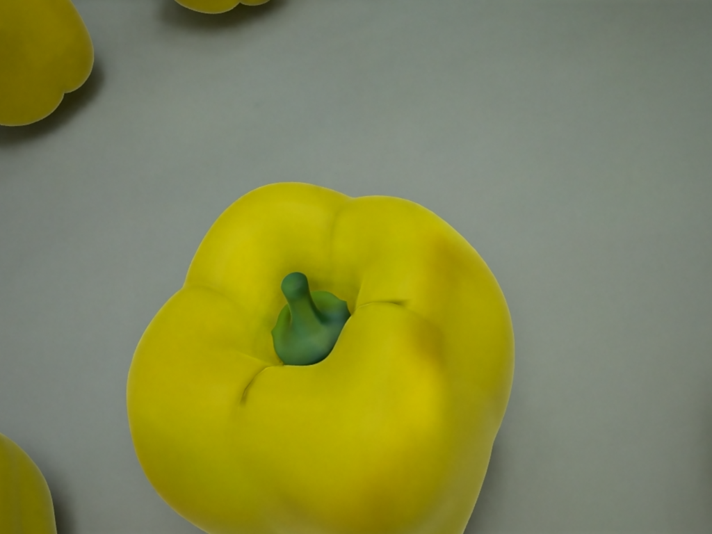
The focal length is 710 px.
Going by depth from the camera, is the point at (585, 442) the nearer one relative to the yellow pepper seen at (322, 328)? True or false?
false

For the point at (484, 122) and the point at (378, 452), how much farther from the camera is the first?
148 mm

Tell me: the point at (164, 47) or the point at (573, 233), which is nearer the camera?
the point at (573, 233)

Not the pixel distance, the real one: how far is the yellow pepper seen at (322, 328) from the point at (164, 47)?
239 mm

